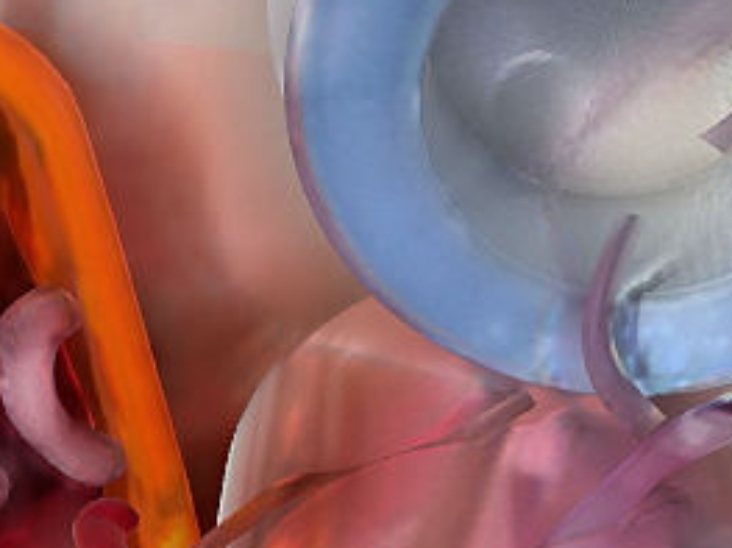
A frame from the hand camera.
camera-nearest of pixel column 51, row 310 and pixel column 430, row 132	Pixel column 430, row 132.
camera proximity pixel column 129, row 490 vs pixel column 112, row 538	Pixel column 112, row 538.
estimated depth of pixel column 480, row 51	217 mm.
